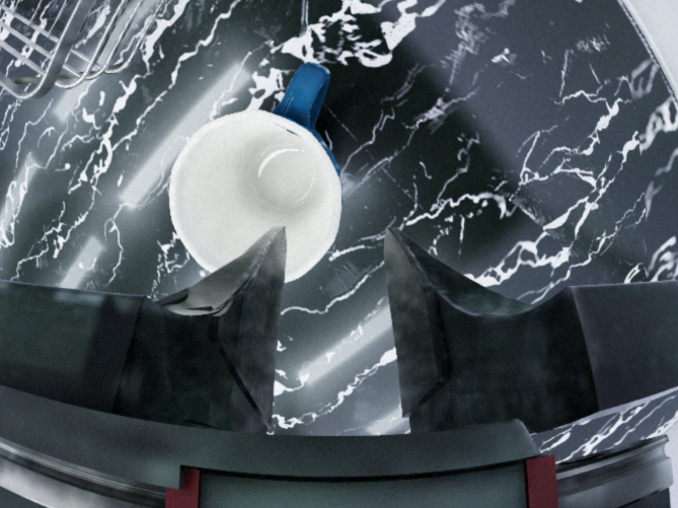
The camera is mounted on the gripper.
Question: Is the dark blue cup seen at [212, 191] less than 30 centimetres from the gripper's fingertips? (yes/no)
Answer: yes

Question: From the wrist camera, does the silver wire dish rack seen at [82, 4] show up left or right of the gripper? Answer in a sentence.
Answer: Horizontally, the silver wire dish rack seen at [82, 4] is offset from the gripper to the left.

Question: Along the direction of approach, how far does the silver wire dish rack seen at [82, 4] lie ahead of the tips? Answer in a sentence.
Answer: Along the gripper's pointing direction, the silver wire dish rack seen at [82, 4] lies ahead of the fingertips by 8.6 centimetres.

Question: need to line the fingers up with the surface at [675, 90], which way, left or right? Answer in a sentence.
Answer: Relative to my fingers, the surface at [675, 90] is on my right.

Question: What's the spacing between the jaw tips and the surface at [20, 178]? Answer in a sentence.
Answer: The gap between the jaw tips and the surface at [20, 178] is about 33.5 centimetres.

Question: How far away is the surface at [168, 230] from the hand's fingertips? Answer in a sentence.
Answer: The Euclidean distance from the gripper fingertips to the surface at [168, 230] is 19.7 centimetres.

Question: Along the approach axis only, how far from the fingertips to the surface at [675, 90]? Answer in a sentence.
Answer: For the fingertips to be even with the surface at [675, 90], the arm must advance 18.7 centimetres.

